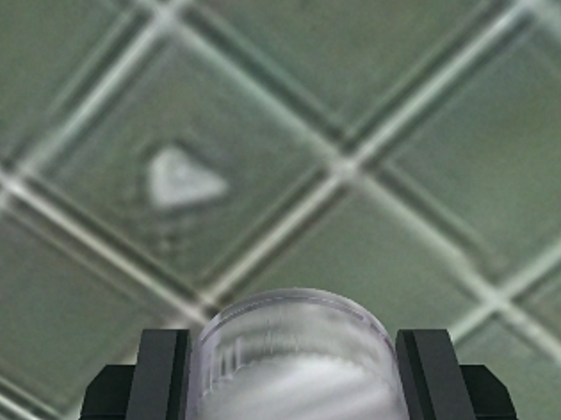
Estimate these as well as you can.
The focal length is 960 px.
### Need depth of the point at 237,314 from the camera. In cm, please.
13.4 centimeters

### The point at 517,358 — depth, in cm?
22.2 centimeters

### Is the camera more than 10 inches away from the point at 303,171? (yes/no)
no

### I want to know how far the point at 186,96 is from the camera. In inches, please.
7.5 inches

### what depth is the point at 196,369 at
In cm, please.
13.3 centimeters

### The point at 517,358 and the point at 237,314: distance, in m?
0.109 meters

